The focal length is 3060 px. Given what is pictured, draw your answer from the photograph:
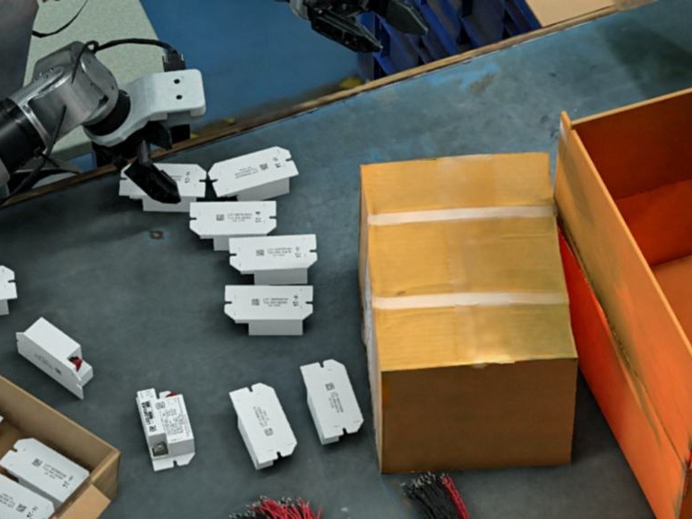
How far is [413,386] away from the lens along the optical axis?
8.847 feet

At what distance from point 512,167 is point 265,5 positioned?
1.40 meters

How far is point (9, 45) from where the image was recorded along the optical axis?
281.7 cm

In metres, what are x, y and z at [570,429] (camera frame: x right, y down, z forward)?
(0.203, 0.154, 2.770)

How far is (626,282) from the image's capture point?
104.54 inches

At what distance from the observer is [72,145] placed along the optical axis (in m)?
3.35

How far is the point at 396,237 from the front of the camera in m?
2.77

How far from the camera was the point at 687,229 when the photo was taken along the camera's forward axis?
2.91 m

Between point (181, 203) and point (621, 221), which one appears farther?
point (181, 203)

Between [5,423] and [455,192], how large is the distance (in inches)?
18.44

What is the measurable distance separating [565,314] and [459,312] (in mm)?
94

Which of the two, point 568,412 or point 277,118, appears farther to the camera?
point 277,118

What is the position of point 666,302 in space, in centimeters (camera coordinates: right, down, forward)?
(26.9, 3.6, 257.1)

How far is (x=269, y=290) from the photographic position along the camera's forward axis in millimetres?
2899

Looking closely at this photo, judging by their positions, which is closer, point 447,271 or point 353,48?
point 447,271

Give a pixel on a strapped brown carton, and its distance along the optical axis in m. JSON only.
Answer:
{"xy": [435, 376], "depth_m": 2.687}

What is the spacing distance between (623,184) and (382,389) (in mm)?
311

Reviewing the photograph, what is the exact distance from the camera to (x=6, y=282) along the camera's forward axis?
290.4 cm

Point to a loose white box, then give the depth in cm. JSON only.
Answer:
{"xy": [341, 406], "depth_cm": 282.0}
